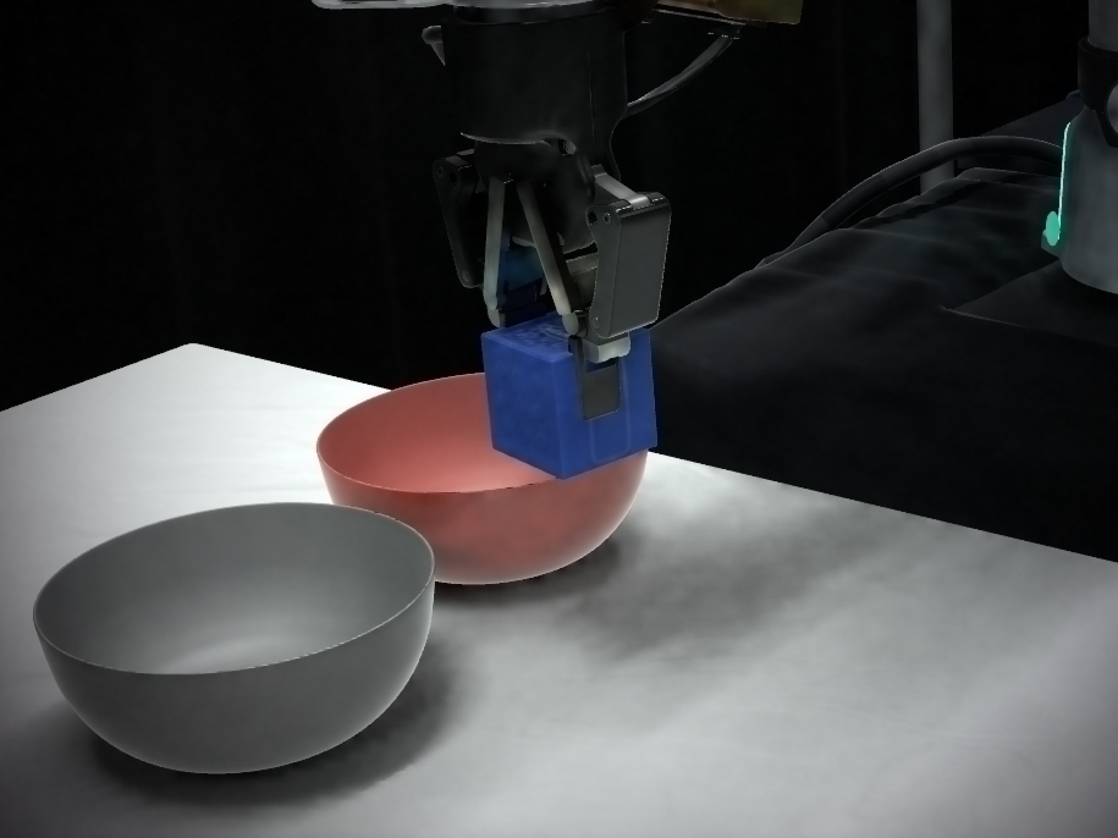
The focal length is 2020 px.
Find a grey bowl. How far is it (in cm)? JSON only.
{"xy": [174, 635], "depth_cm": 93.5}
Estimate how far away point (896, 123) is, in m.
2.470
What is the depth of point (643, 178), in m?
2.101
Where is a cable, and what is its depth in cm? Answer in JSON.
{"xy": [1017, 143], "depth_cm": 147.2}
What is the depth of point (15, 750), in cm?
88.1
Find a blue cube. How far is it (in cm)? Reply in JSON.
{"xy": [537, 353], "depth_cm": 86.4}
